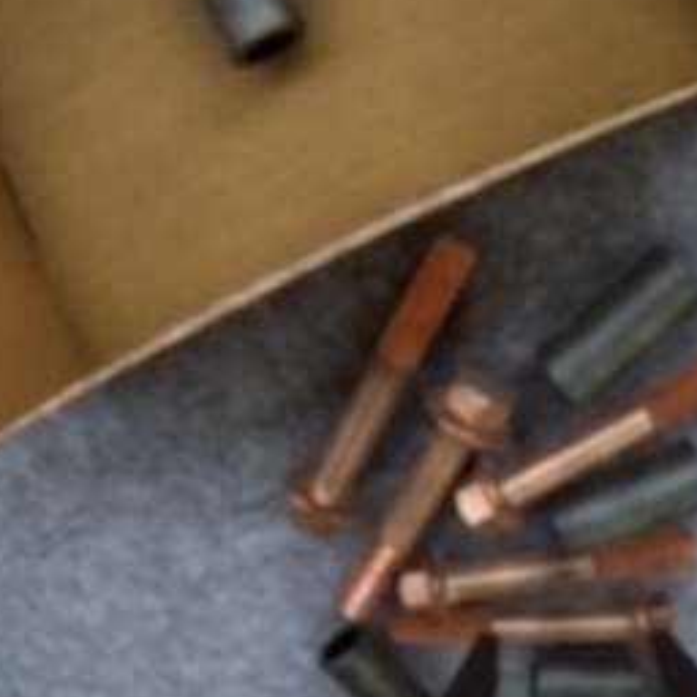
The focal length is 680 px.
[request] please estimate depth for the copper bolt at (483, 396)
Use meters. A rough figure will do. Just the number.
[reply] 0.14
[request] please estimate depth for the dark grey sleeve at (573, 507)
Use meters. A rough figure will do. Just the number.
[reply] 0.14
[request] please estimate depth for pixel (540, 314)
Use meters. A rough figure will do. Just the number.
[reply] 0.15
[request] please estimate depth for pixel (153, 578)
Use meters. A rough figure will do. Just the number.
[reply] 0.19
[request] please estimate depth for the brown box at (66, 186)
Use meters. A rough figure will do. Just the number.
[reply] 0.16
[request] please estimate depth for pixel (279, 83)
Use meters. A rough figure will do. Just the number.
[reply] 0.14
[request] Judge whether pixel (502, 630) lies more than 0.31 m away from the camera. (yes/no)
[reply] no
